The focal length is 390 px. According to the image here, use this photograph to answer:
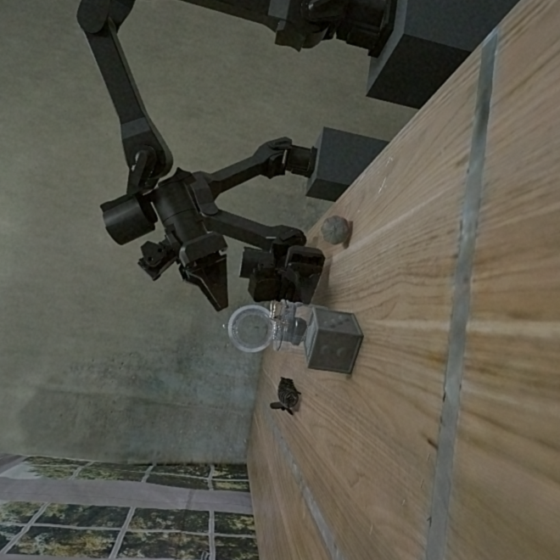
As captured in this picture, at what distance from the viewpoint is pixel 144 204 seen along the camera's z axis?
59.8 centimetres

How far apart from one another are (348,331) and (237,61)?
59.24 inches

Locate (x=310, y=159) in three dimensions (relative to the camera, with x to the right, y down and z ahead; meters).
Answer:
(0.080, -0.316, 1.038)

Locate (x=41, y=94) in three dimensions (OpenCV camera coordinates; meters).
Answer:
(-0.888, -0.690, 1.493)

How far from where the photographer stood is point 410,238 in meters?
0.37

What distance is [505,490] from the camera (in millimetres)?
200

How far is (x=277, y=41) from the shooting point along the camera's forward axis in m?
0.58

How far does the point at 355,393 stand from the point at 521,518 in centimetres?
25.5

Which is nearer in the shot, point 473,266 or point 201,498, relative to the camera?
point 473,266

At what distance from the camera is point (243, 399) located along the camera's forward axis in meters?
1.47

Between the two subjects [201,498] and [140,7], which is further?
[140,7]

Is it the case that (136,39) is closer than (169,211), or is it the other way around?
(169,211)

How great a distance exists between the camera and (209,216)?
819mm

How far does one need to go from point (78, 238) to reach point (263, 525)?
1.15 meters

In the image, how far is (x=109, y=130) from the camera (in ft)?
4.96

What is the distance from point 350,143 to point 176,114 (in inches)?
33.22

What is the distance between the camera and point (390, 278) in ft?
1.30

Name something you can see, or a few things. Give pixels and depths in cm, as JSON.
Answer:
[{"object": "dark grey block", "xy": [334, 335], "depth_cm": 44.4}, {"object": "clear hinged jar", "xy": [292, 326], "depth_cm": 58.3}]
